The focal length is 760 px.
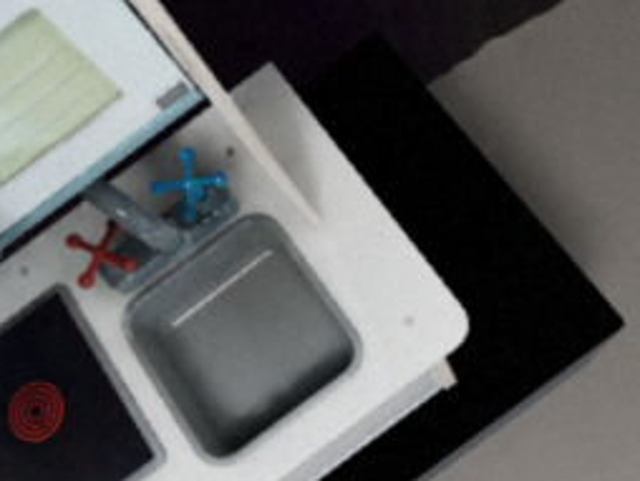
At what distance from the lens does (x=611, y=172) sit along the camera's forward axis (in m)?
1.395

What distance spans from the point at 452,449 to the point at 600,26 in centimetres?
95.5

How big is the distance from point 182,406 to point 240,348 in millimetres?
79

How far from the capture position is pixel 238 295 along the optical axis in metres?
0.698

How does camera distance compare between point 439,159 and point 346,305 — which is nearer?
point 346,305

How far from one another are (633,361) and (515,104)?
1.759 feet

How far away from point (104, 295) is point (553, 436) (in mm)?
912

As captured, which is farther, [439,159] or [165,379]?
[439,159]

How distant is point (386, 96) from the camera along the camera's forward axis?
1.072 m

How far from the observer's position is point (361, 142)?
41.83 inches

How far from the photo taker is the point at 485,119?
1.479 meters

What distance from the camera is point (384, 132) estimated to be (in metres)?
1.059

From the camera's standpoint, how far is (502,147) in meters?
1.456

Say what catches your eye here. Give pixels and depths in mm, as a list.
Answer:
- sink basin [225, 384]: 678 mm

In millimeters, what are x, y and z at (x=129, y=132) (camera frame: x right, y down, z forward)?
(-96, -55, 395)

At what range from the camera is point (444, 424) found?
0.933 m

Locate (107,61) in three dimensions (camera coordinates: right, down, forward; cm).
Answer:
(-9.4, -7.9, 34.6)
